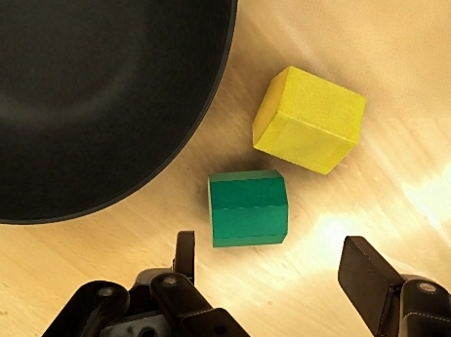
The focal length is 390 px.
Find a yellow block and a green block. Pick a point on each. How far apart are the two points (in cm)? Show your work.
Yellow block: at (285, 127), depth ≈ 17.4 cm
Green block: at (250, 217), depth ≈ 18.9 cm
Difference in the image plane ≈ 4.3 cm
Depth difference = 18.9 − 17.4 = 1.5 cm
Straight-line distance = √(difference in the image plane² + depth difference²) = √(4.3² + 1.5²) = 4.6 cm
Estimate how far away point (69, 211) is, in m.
0.16
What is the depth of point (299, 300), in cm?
25.0
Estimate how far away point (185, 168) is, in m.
0.22
